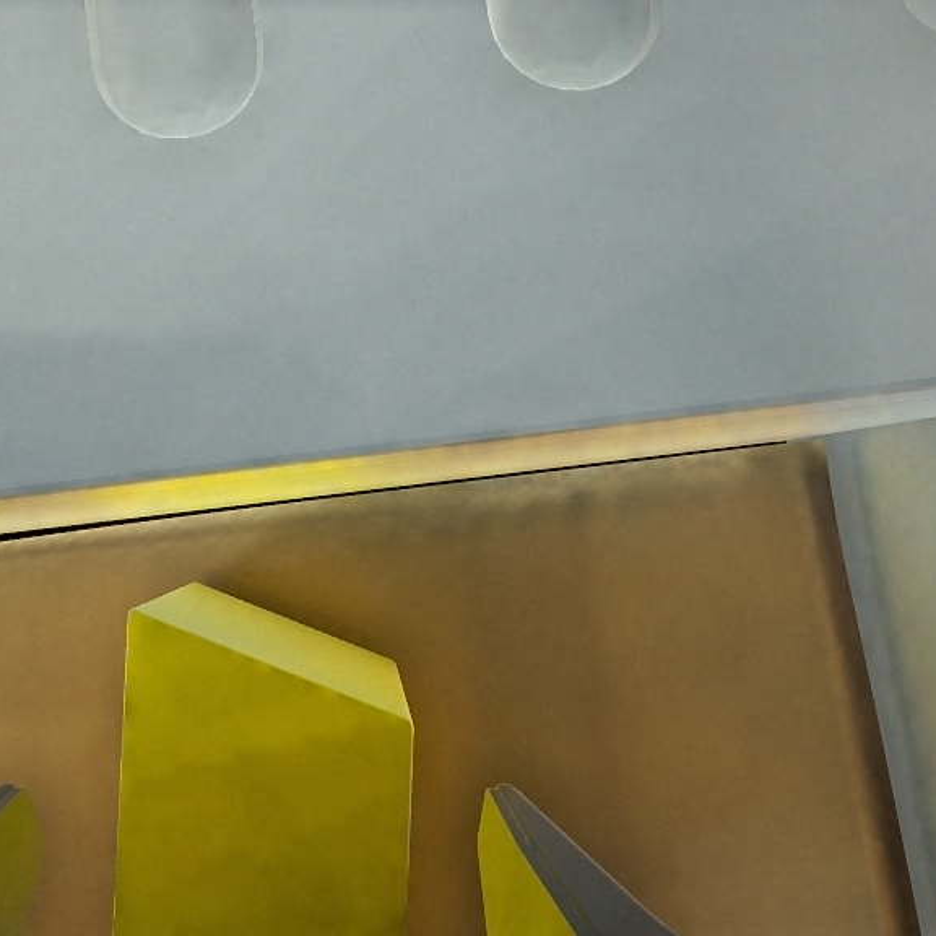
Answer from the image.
the spot at pixel (587, 826) offset left or right of the gripper:
4 centimetres to the right.
the spot at pixel (684, 462) offset left or right of the gripper:
5 centimetres to the right.
the spot at pixel (407, 647) offset left or right of the gripper:
2 centimetres to the right.
